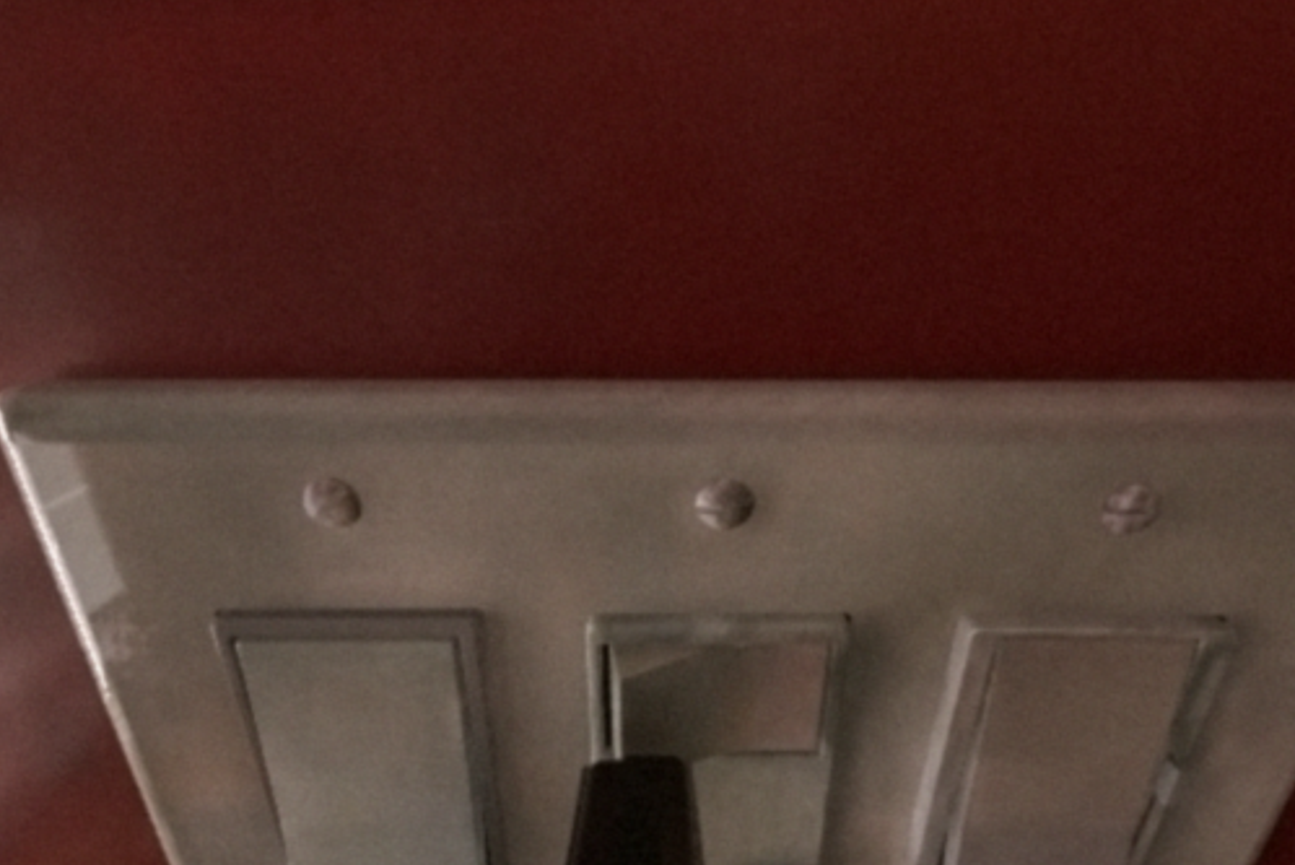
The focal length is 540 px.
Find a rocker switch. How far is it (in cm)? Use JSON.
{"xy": [1070, 811], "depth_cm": 7.3}
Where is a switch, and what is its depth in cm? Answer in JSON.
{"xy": [678, 710], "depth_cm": 6.8}
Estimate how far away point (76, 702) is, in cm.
8.2
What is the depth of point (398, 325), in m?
0.064
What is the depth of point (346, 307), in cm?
6.3
